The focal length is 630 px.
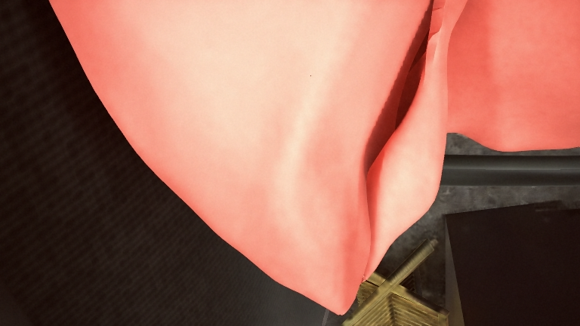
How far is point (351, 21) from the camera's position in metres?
0.094

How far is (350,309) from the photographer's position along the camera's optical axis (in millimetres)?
1963

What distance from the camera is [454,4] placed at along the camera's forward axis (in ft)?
0.449

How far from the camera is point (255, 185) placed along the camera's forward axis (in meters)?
0.106

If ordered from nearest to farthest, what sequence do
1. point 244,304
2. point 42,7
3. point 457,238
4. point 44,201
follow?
point 42,7, point 44,201, point 244,304, point 457,238

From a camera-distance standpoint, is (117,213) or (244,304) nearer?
(117,213)

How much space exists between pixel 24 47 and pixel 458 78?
11.7 centimetres

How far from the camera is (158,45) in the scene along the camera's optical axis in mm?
100

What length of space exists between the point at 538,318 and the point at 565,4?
1.361 m

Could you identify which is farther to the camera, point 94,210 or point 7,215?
point 94,210

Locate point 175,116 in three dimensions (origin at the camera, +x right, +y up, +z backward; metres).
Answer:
(-0.020, 0.008, -0.108)

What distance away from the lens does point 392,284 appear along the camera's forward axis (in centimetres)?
162.3

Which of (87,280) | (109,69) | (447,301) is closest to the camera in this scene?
(109,69)

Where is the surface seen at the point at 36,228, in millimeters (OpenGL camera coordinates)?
(-63, -16, -156)

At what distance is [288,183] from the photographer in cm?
10.2

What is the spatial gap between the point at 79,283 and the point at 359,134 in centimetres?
10.5

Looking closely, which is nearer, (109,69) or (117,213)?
(109,69)

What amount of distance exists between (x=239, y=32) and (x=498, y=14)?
9.7 centimetres

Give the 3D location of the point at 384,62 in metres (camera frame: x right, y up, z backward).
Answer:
(0.016, 0.017, -0.106)

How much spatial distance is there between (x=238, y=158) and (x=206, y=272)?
0.142 metres

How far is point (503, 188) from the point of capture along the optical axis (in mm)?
1552

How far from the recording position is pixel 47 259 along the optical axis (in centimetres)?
16.4
